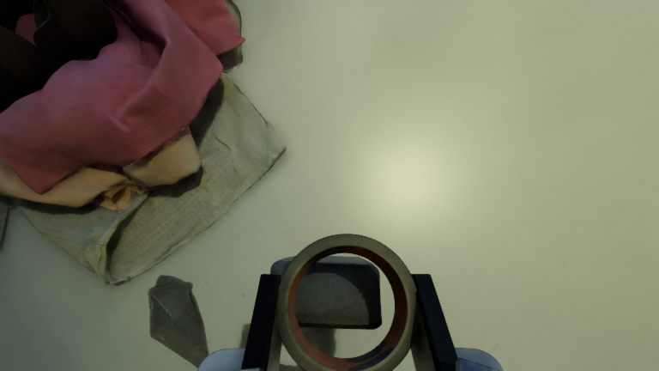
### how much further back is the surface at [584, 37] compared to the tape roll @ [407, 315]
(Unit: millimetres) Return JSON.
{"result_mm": 196}

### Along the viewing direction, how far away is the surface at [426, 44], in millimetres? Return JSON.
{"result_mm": 319}

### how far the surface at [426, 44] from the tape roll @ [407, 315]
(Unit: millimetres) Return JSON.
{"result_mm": 259}

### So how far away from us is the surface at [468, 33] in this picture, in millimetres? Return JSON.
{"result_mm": 320}

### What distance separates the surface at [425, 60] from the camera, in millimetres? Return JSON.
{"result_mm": 317}

